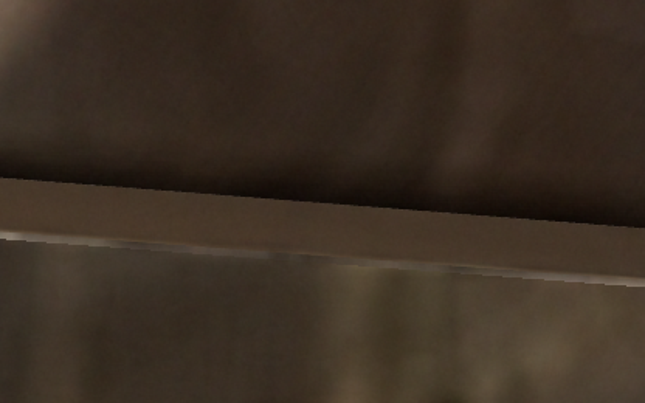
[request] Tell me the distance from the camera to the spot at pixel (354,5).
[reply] approx. 11.3 cm
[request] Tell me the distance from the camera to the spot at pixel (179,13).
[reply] approx. 11.3 cm
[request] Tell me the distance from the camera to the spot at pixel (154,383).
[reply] approx. 10.7 cm
